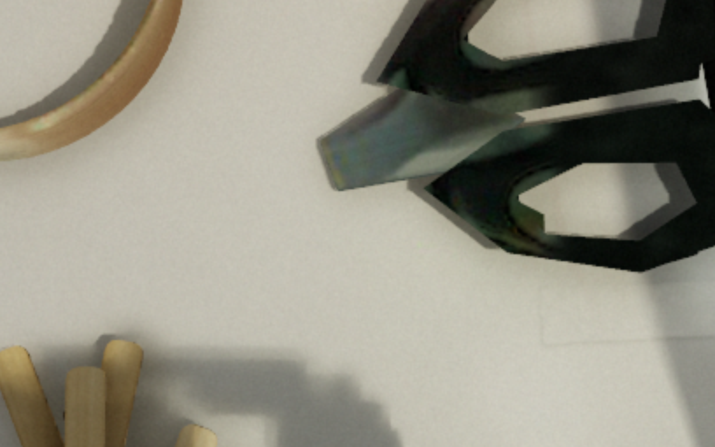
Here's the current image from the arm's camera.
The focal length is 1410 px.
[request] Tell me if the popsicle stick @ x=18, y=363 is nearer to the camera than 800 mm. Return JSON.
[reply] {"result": true}
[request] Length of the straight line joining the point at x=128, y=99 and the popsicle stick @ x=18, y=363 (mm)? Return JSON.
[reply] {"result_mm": 66}
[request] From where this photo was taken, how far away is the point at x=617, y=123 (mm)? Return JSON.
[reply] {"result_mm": 324}
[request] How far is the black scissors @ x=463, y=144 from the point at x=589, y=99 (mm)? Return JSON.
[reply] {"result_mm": 31}
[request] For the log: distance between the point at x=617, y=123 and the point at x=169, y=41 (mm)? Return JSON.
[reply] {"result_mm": 107}
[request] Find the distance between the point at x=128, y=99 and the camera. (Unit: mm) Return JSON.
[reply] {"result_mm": 333}
